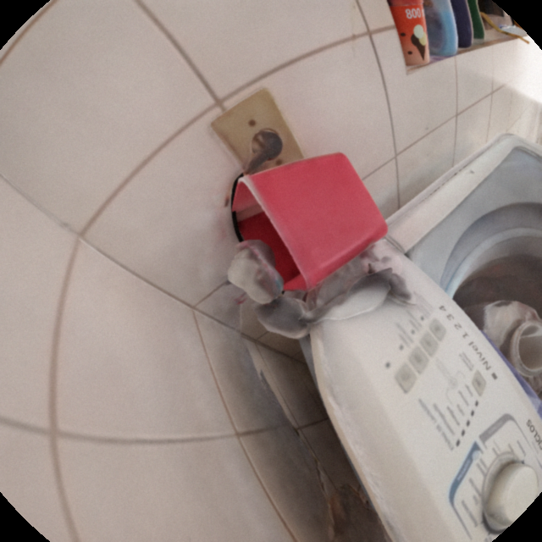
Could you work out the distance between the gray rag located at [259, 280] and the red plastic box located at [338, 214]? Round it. 9 centimetres.
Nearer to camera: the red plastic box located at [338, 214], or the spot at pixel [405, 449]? The spot at pixel [405, 449].
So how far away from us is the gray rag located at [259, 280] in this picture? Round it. 22 centimetres.
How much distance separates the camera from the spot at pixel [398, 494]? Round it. 9 centimetres.
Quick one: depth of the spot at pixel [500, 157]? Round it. 26 centimetres.
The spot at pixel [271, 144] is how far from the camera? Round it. 23 centimetres.
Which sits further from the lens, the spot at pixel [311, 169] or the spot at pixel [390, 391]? The spot at pixel [311, 169].
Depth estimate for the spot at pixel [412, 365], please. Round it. 16 centimetres.
